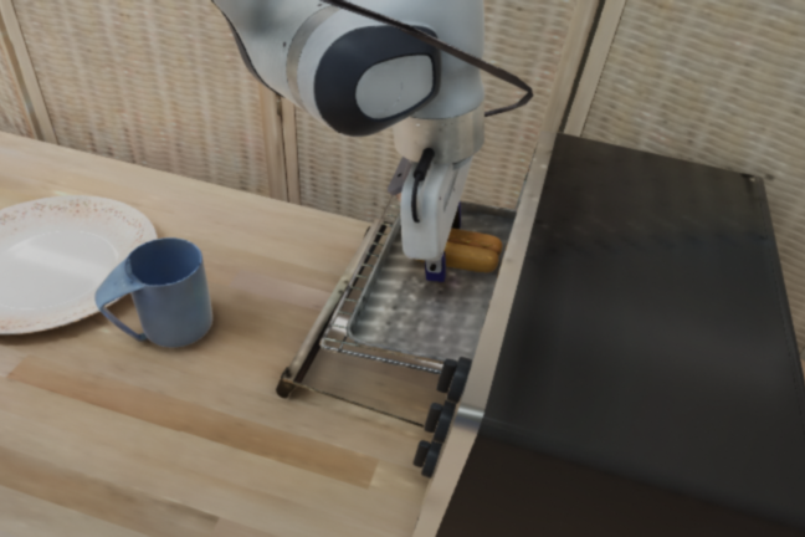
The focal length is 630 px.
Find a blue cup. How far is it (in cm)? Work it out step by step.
Location: (152, 272)
Edges: (142, 243), (161, 345)
Apparent size = sqrt((161 - 142)**2 + (345 - 243)**2) = 104 px
True size ~ 11.4 cm
Depth = focal length * true size / apparent size = 630 * 11.4 / 104 = 69.1 cm
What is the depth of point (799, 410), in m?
0.452
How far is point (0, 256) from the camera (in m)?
0.795
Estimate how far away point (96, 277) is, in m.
0.783
